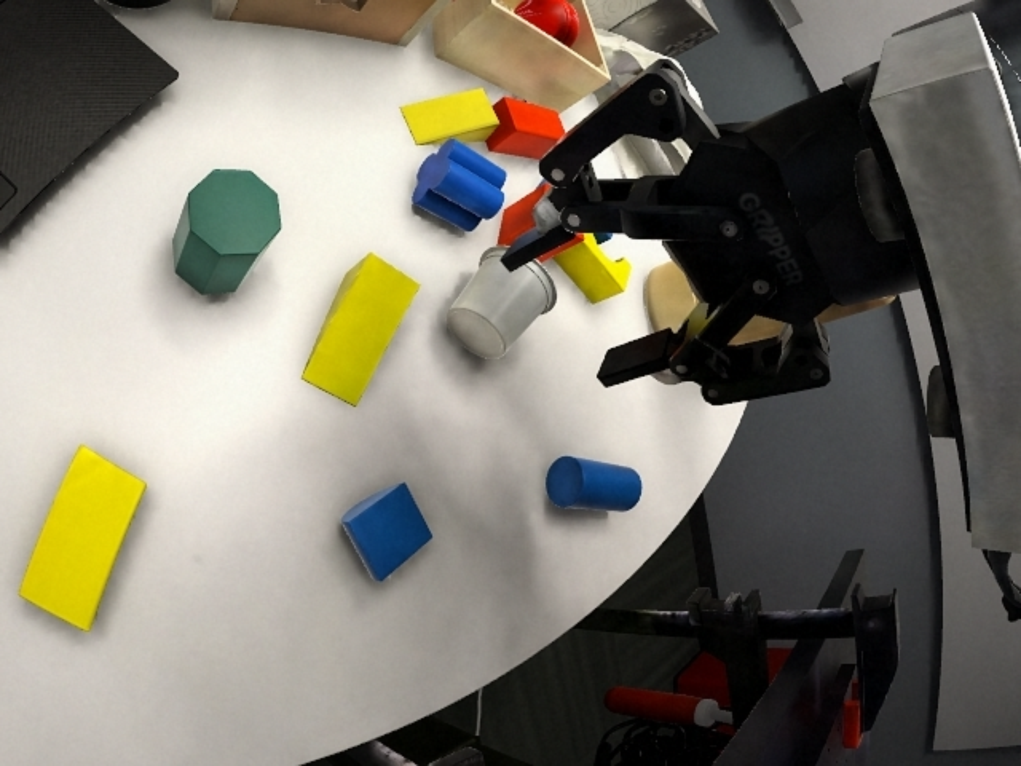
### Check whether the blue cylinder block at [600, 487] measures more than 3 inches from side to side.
No

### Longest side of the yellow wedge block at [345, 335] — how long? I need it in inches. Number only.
2.6

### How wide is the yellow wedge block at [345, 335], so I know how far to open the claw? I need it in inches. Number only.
1.3

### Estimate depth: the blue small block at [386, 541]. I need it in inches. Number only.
8.3

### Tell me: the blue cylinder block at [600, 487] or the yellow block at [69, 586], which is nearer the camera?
yellow block

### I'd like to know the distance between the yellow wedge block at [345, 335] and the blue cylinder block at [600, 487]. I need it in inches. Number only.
6.6

